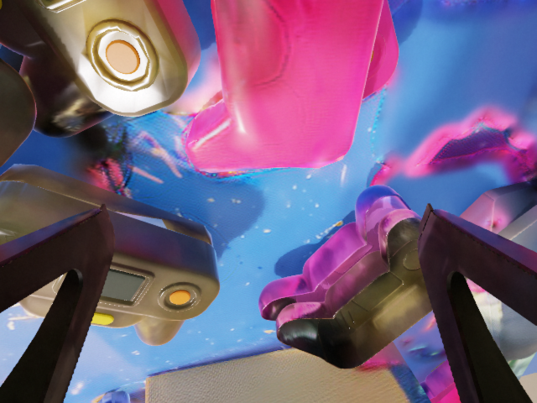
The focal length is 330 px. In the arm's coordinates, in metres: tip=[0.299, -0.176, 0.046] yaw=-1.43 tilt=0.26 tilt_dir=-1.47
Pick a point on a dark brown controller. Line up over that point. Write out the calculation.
Dark brown controller: pixel (80, 191)
Where the gripper would land: (232, 144)
Gap right in the picture ≈ -0.070 m
Gap up in the picture ≈ -0.020 m
Picture right, in the arm's axes = (cos(yaw), sin(yaw)) = (cos(-1.43), sin(-1.43)) = (0.140, -0.990)
Picture up, in the arm's axes = (-sin(yaw), cos(yaw)) = (0.990, 0.140)
Move = gap right * picture right + gap up * picture up = -0.070 * (0.140, -0.990) + (-0.020) * (0.990, 0.140) = (-0.030, 0.067) m
Goal = tip + move = (0.299, -0.176) + (-0.030, 0.067) = (0.269, -0.109) m
Length of the move = sqrt((-0.030)^2 + 0.067^2) = 0.073 m
Already lined up (within 0.02 m)? 0.073 >= 0.02, so no
